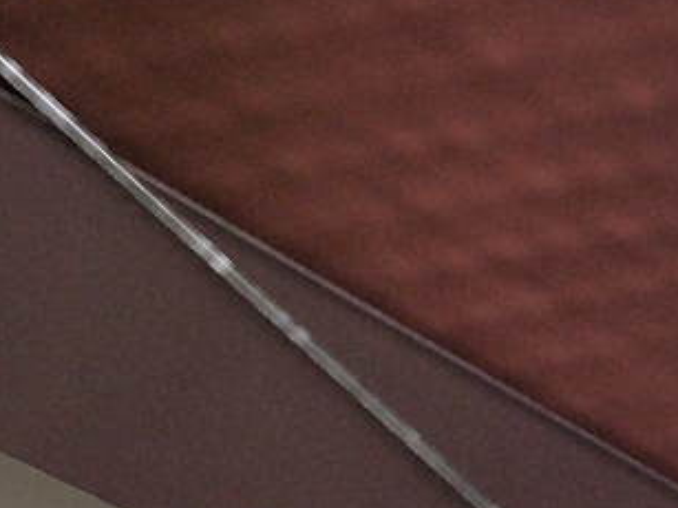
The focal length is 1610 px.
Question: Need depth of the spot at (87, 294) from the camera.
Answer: Estimated at 0.229 metres.

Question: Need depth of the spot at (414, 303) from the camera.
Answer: Estimated at 0.239 metres.

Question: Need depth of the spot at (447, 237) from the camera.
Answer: Estimated at 0.233 metres.

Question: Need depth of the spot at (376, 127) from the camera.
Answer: Estimated at 0.222 metres.

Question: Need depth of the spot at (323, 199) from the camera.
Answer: Estimated at 0.227 metres.

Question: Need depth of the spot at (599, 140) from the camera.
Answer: Estimated at 0.228 metres.

